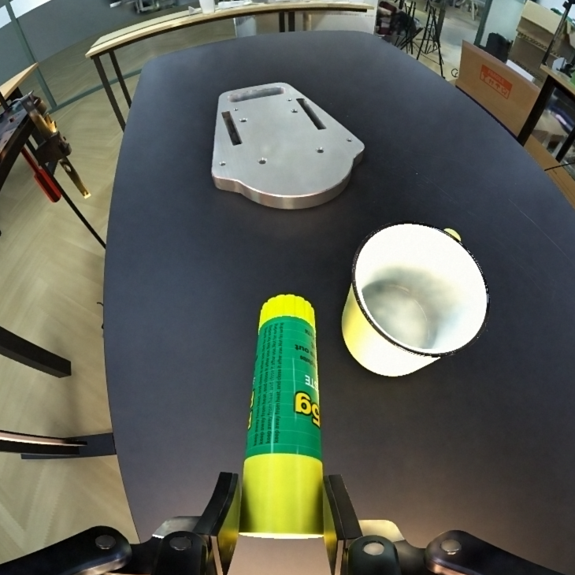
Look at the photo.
1. I want to know how far the yellow cup located at 430,306 is from the camera.
A: 5.8 in B: 9.3 in
B
2. Camera-wise, the spot at 500,478 or the spot at 38,179, which is closer?
A: the spot at 38,179 B: the spot at 500,478
B
3. Estimate how far the spot at 146,281 lies from the yellow cup located at 430,306 in the physical scene.
A: 21.5 in B: 10.5 in
B
4. Let me know the depth of the spot at 496,135.
A: 15.8 in B: 8.3 in C: 2.3 in D: 4.3 in
A
5. Checking: how far is the spot at 447,475 from my camera right now?
A: 1.4 in B: 7.3 in C: 4.2 in D: 2.4 in
B
